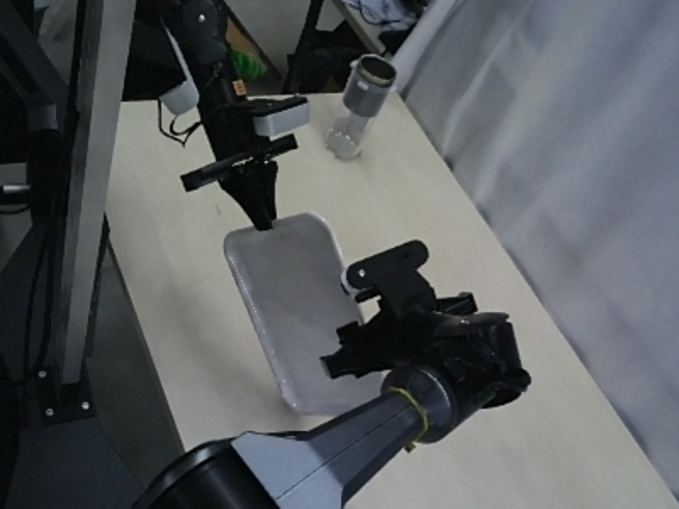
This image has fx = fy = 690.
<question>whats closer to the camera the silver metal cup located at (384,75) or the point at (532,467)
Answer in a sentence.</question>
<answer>It looks like the point at (532,467) is nearer.</answer>
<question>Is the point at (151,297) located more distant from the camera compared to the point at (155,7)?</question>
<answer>Yes.</answer>
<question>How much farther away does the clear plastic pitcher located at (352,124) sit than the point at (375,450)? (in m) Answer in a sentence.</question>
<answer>The clear plastic pitcher located at (352,124) is 0.844 m farther back.</answer>
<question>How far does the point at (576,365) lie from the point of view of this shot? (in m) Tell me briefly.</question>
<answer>1.163 m.</answer>
